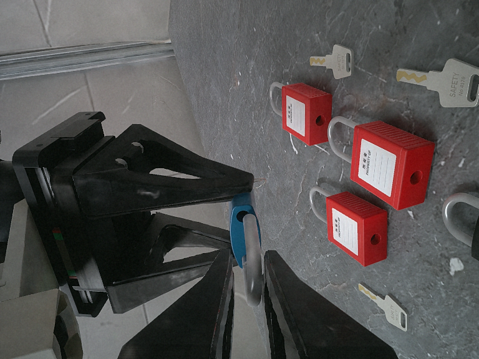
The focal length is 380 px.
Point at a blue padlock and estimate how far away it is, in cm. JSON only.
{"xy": [242, 208], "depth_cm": 17.5}
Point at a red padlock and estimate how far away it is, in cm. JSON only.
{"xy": [314, 103], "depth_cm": 28.0}
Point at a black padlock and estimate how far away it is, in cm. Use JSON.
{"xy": [453, 201], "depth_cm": 19.4}
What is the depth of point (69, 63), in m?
0.76
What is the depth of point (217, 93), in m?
0.55
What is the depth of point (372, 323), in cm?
31.0
